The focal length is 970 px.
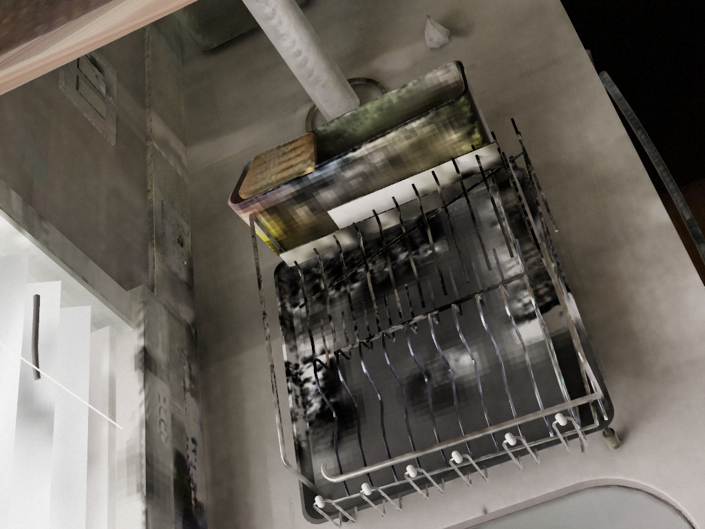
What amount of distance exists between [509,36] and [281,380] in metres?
0.617

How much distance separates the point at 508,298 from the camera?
111.6 cm

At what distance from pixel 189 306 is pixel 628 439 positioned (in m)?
0.646

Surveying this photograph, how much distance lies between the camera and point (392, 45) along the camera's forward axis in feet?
5.057

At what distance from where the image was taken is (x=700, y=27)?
71.32 inches

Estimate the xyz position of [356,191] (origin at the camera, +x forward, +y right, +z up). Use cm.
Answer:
(122.7, 0.5, 9.3)

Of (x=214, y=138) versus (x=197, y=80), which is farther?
(x=197, y=80)

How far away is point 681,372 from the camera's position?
1.043 metres

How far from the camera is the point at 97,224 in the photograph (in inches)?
48.64

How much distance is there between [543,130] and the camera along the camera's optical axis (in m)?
1.313

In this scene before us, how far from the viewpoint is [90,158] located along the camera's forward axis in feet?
4.229

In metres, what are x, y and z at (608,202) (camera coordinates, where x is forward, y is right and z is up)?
(1.205, 0.318, 0.077)

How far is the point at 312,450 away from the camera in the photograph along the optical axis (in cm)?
111.3

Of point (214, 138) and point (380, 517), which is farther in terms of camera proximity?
point (214, 138)

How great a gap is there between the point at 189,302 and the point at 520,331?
1.707 ft

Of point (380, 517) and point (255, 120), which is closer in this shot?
point (380, 517)

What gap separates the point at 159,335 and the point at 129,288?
7.8 centimetres

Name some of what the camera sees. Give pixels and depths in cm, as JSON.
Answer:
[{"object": "crumpled wrapper", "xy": [438, 34], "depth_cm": 146.0}, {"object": "paper towel roll", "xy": [325, 83], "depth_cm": 140.5}, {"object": "dark grey strip", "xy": [681, 206], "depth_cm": 125.4}, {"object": "dish drying rack", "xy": [474, 315], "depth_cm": 112.3}]
